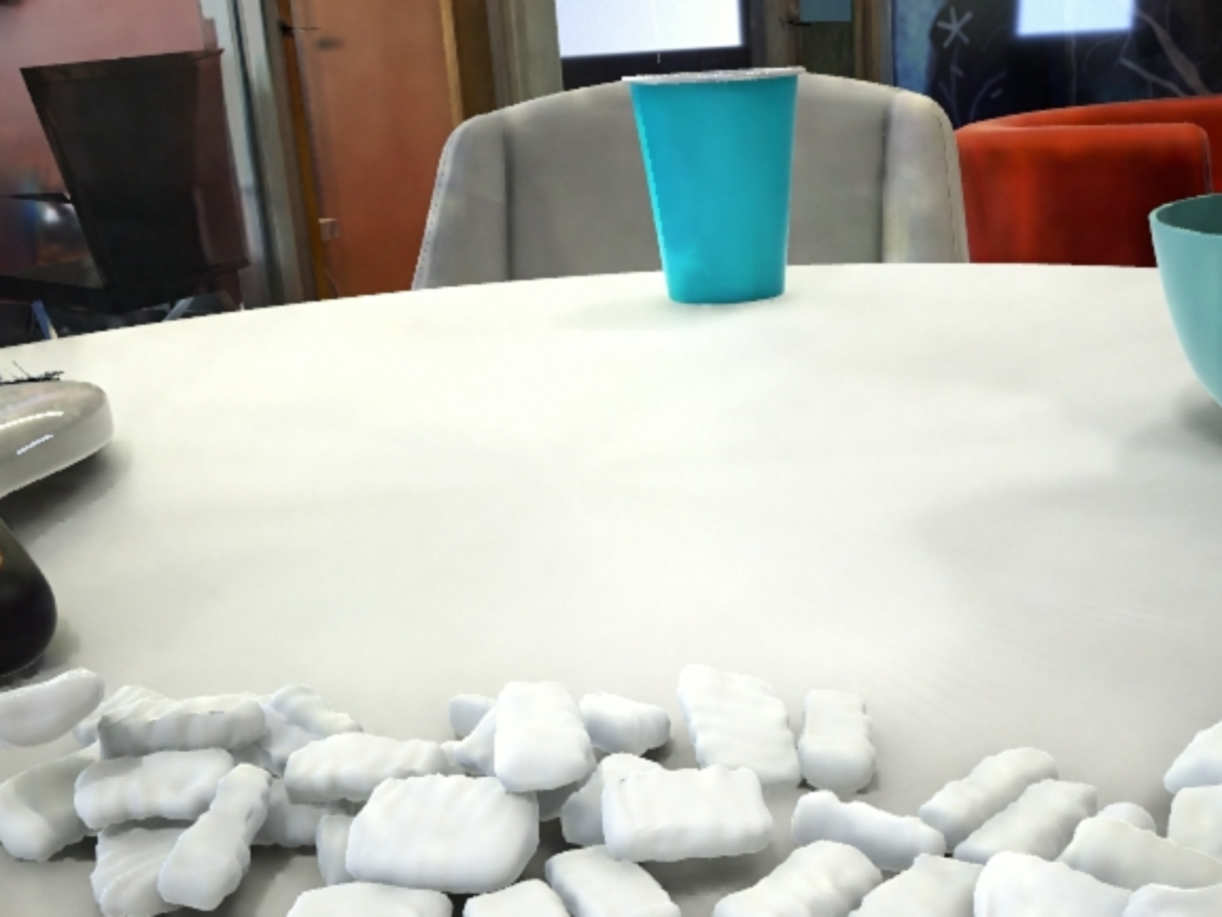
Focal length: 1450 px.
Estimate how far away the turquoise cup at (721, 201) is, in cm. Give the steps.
Real span ≈ 11.8 cm
Endpoints: (713, 72), (728, 303)
Apparent span = √((728 − 713)² + (303 − 72)²) = 231 px
Distance from the camera = focal length × real span / apparent span = 1450 × 11.8 / 231 = 74.1 cm
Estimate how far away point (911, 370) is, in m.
0.584
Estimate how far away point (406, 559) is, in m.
0.395
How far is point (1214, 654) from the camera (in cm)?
30.3
